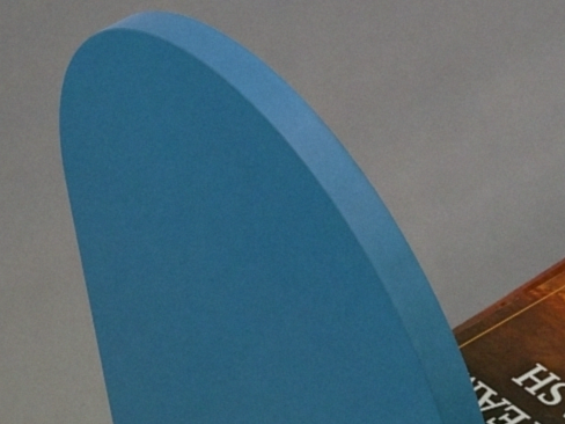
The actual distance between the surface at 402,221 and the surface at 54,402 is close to 0.2 metres.
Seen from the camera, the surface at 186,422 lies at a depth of 0.9 metres.
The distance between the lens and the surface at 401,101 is 1.3 metres.
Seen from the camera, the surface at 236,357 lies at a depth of 0.8 metres.
